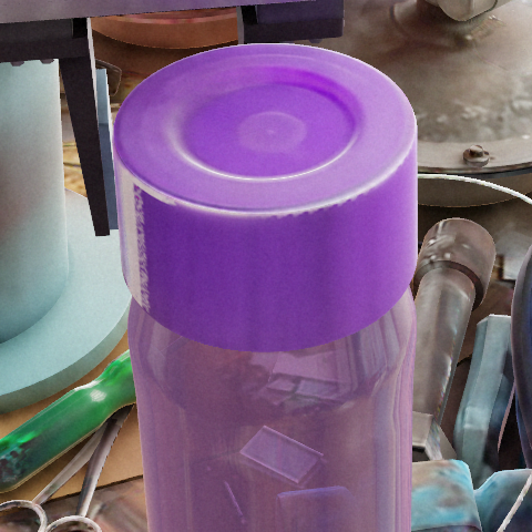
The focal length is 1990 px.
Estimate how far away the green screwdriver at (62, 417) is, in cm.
76.2
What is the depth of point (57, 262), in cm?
78.6
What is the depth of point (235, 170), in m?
0.461
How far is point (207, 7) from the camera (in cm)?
52.8
